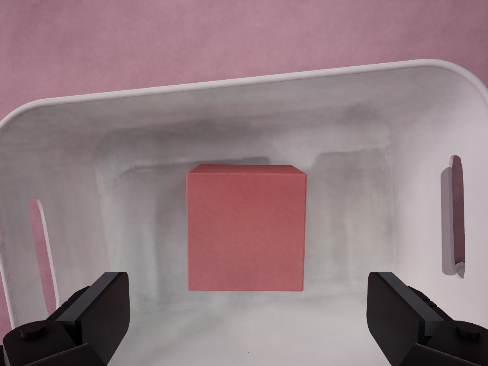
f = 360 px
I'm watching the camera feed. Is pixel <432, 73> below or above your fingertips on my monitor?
In the shot, pixel <432, 73> is above the fingertips.
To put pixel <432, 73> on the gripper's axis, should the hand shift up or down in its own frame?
In the tool frame, the vertical direction toward pixel <432, 73> is up.
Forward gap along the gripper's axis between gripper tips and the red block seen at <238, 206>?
I'd say 8.3 cm.
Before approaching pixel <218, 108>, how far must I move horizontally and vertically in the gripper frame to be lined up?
The in-plane displacement from the gripper axis to pixel <218, 108> amounts to 1.7 cm to the left and 7.4 cm up.
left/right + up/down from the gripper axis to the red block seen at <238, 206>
Move 0.5 cm to the left and 1.6 cm up.
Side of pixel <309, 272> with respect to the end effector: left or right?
It's right for pixel <309, 272>.
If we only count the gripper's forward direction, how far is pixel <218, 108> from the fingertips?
Pixel <218, 108>: 9.6 cm.
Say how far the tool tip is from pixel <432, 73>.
Close to 13.7 cm.
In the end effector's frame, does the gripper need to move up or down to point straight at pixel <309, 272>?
In gripper coordinates, pointing straight at pixel <309, 272> requires the gripper to move down.
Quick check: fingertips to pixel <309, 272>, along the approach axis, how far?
Still 15.1 cm.
